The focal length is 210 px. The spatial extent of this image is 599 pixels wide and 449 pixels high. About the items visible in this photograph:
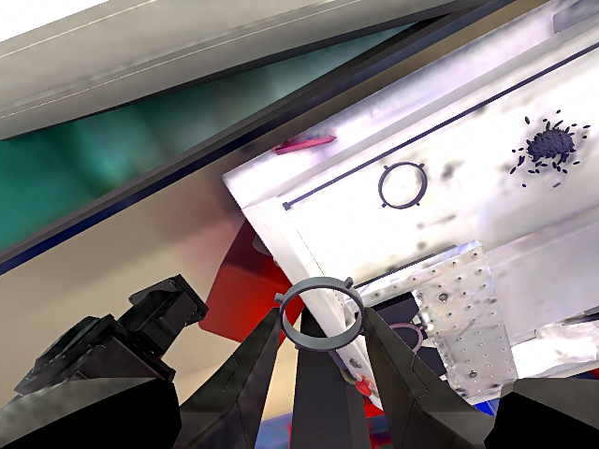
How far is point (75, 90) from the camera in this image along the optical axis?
13.6 cm

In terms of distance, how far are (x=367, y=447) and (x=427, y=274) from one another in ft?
1.739

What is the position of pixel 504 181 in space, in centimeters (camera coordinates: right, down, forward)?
(21.1, -4.4, 19.7)

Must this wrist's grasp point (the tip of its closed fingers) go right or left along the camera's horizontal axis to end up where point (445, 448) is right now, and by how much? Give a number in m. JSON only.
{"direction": "right", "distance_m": 0.023}

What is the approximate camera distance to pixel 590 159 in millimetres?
182

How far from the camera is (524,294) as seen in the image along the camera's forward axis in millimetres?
212

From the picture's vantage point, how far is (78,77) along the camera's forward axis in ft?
0.417

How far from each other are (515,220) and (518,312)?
10.8 centimetres

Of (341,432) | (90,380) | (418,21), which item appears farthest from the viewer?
(341,432)

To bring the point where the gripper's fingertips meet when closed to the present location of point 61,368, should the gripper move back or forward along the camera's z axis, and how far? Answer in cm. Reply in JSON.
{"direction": "forward", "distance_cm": 3.6}

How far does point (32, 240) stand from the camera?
0.881 ft

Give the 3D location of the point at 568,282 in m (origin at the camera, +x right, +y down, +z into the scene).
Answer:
(0.295, 0.063, 0.204)

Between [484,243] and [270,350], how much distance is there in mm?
259

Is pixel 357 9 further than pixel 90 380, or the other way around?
pixel 357 9

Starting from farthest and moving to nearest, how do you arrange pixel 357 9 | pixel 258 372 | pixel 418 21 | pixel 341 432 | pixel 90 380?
1. pixel 341 432
2. pixel 418 21
3. pixel 357 9
4. pixel 258 372
5. pixel 90 380

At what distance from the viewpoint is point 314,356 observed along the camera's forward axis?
24.28 inches

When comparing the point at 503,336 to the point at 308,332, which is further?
the point at 308,332

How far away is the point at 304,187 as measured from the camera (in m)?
0.219

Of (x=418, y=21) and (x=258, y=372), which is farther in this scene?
(x=418, y=21)

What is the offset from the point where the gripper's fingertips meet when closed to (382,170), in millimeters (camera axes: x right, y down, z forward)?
(73, -103, 89)

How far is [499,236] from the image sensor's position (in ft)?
0.712

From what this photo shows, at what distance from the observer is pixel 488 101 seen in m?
0.175

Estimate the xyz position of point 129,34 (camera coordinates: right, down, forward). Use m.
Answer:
(-0.073, -0.084, 0.103)

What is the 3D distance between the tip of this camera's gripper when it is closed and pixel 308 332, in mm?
670

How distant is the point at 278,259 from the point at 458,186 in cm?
22.6

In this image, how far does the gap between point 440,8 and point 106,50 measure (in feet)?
0.694

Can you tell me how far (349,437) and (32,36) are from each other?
626 mm
